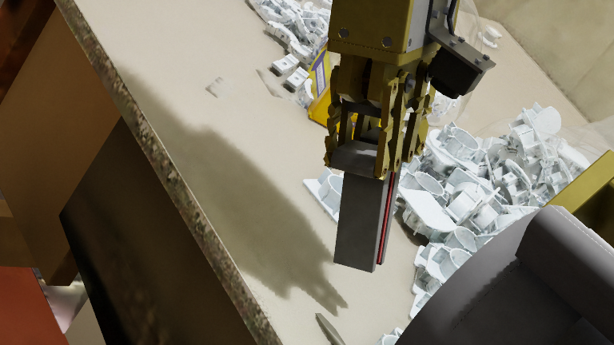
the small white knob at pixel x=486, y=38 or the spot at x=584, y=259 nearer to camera spot at x=584, y=259
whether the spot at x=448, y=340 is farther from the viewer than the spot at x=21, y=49 No
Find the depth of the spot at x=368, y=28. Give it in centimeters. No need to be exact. 61
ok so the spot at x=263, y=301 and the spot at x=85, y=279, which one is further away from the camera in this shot spot at x=85, y=279
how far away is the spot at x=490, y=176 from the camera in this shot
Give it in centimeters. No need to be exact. 89
